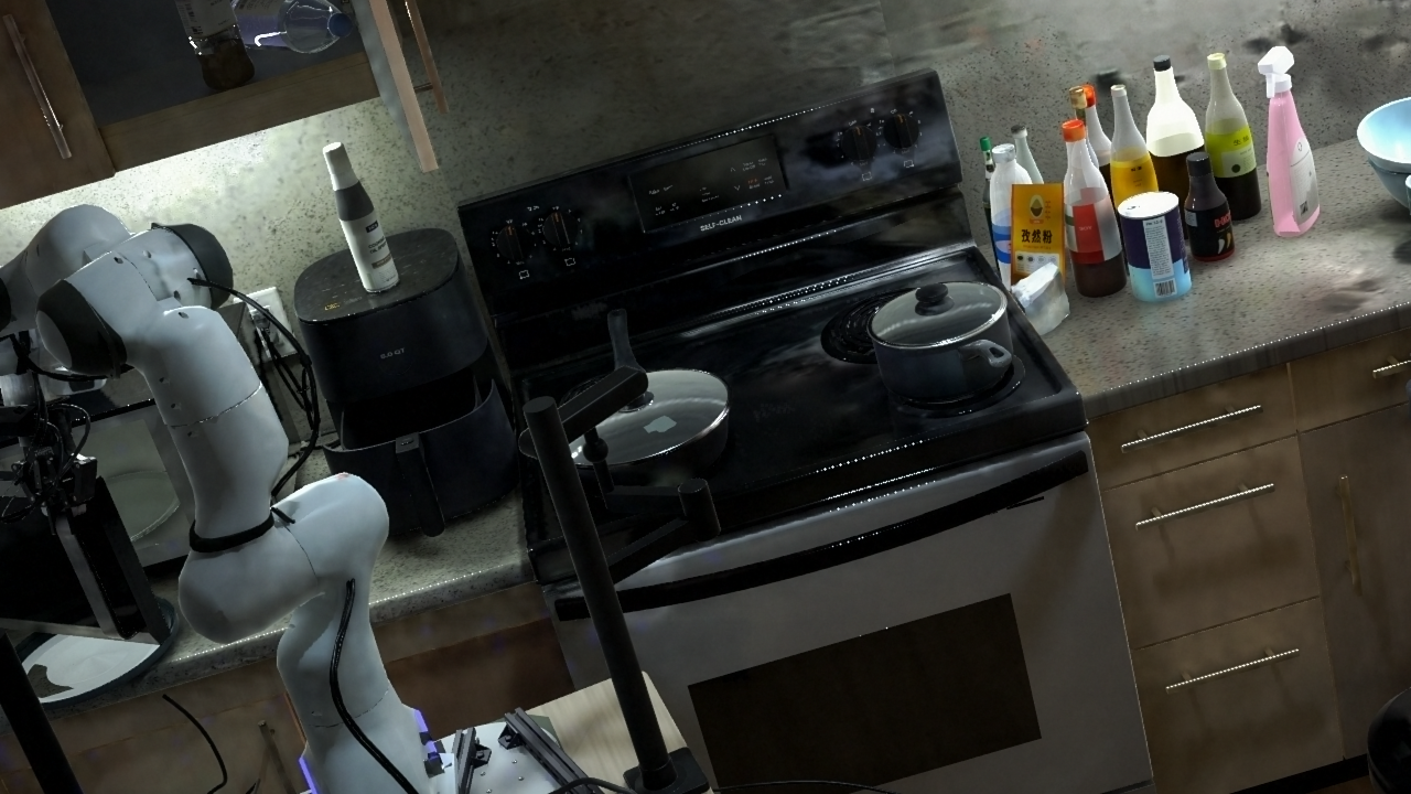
1. Could you estimate how far the drawer located at (1187, 548) is from the camera (m)?
2.93
2. Figure out the length of the saucepan lid located at (939, 309). Give it in m.
0.19
3. Could you estimate how far the bottle located at (213, 43) is from the camera (m)?
2.75
4. From where this photo was taken, how far away is the saucepan lid located at (939, 309) (m)?
2.74
